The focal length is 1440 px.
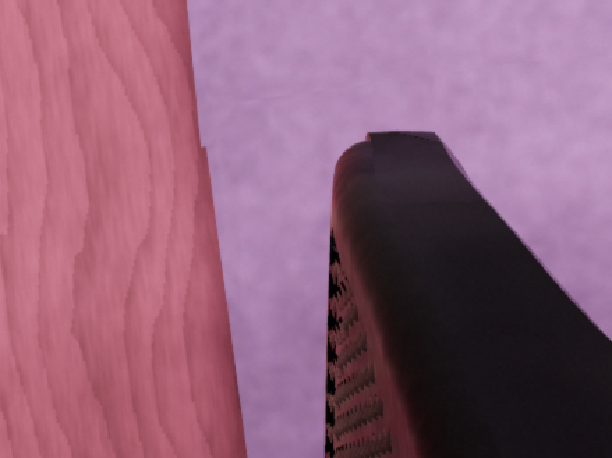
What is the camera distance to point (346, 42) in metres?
0.181

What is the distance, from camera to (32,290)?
0.654 feet

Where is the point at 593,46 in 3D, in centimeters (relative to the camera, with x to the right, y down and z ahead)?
(3.5, -2.2, 17.5)

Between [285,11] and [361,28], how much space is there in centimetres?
1.0

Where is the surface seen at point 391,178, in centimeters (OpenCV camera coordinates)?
(0.4, -0.3, 7.6)

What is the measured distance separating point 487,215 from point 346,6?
0.113 m

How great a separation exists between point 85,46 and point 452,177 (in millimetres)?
129

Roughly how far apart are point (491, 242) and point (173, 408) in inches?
5.23

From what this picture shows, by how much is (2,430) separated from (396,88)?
0.074 meters

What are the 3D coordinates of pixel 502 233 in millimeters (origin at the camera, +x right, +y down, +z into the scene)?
(9, 0, 69)

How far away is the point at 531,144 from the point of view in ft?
0.581

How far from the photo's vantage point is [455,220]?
7.1 cm

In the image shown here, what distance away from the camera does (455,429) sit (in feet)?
0.177

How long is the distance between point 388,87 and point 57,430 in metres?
0.067

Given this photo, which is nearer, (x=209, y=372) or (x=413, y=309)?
(x=413, y=309)

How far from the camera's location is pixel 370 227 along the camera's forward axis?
0.231 feet

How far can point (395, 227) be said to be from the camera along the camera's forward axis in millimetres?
70

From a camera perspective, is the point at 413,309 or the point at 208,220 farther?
the point at 208,220

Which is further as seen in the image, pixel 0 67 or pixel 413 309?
pixel 0 67

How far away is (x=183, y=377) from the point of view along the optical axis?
19.6 cm

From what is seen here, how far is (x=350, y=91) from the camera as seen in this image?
0.595 ft
